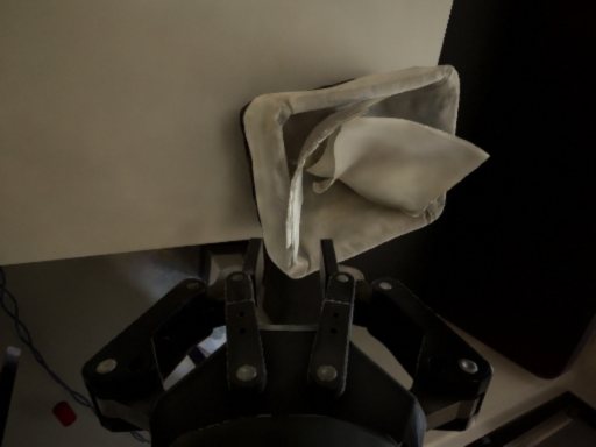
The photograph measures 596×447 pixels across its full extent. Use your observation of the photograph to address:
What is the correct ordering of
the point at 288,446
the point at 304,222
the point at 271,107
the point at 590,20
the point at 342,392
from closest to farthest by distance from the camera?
the point at 288,446 < the point at 342,392 < the point at 271,107 < the point at 304,222 < the point at 590,20

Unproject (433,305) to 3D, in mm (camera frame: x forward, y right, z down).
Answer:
(992, 384, 233)

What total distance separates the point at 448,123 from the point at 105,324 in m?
1.134

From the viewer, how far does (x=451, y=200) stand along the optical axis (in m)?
0.899

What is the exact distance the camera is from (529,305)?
2.603ft

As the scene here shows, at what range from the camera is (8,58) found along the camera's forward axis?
22.1 centimetres

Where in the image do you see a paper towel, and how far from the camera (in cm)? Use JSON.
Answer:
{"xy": [373, 147], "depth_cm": 29.7}

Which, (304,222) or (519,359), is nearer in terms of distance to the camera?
(304,222)

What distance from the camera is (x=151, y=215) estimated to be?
301mm

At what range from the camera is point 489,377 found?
0.113 m

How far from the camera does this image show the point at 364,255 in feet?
2.724

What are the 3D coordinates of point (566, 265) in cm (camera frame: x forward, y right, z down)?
(73.0, 55.9, 8.9)

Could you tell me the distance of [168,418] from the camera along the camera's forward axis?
102 millimetres

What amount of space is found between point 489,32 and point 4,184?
2.844ft

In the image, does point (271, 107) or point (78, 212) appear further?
point (78, 212)

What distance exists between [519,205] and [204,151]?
2.490 ft

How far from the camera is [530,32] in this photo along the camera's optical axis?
0.746 m

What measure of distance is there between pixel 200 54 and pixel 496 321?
891mm
